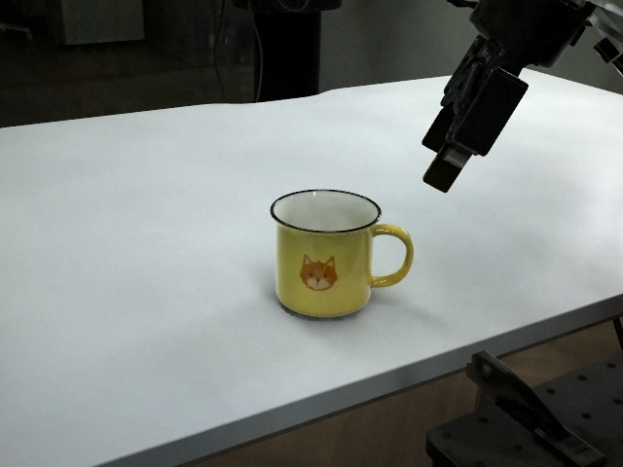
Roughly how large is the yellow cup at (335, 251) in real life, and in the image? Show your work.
Actual span ~ 12.0 cm
Opposite edges: (275, 257), (414, 245)
Span in pixels = sqrt((414 - 275)**2 + (257 - 245)**2) = 140 px
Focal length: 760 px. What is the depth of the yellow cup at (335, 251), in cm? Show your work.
Depth = focal length * actual span / span in pixels = 760 * 12.0 / 140 = 65.1 cm
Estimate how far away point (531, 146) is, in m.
1.12
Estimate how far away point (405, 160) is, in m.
1.05
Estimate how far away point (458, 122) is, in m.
0.56
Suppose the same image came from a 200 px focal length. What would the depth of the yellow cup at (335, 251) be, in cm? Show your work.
Depth = focal length * actual span / span in pixels = 200 * 12.0 / 140 = 17.1 cm
